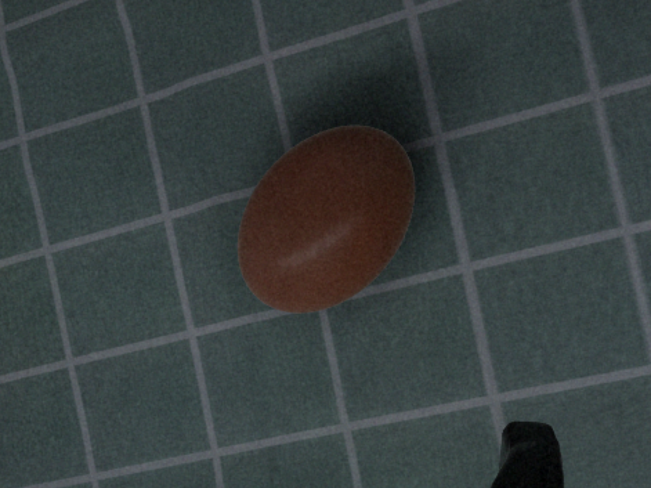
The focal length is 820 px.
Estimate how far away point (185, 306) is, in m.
0.268
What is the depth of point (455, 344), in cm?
24.4
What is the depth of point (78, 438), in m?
0.279
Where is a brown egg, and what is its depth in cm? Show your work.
Pixel: (333, 252)
Opposite edges: (252, 293), (400, 145)
Apparent size = √((400 - 252)² + (293 - 145)²) = 209 px
True size ≈ 5.7 cm
Depth = focal length · true size / apparent size = 820 · 5.7 / 209 = 22.4 cm
